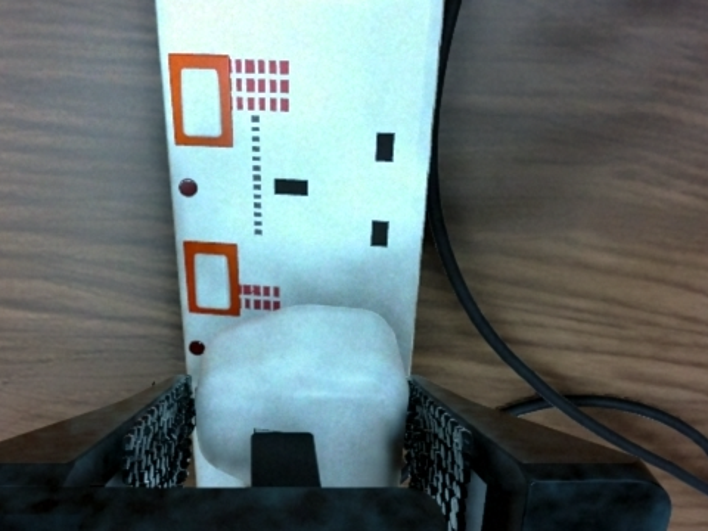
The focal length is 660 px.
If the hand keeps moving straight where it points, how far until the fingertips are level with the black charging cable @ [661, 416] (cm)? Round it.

Something like 4 centimeters.

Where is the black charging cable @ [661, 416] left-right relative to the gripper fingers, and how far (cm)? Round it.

Close to 12 centimeters to the right.

